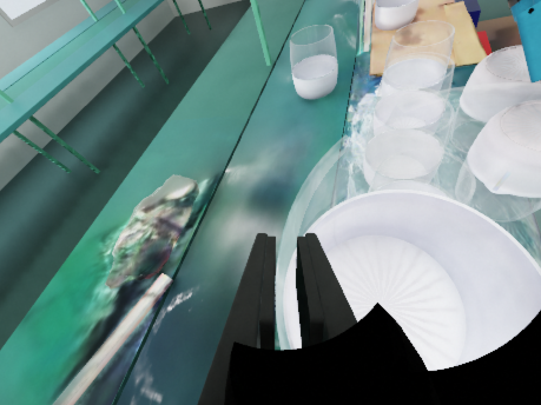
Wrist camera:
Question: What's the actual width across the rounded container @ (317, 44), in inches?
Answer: 6.0

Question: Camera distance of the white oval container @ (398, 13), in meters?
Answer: 0.910

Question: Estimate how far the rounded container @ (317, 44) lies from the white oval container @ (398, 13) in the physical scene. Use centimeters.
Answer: 47.6

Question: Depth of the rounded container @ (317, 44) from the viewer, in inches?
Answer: 28.3

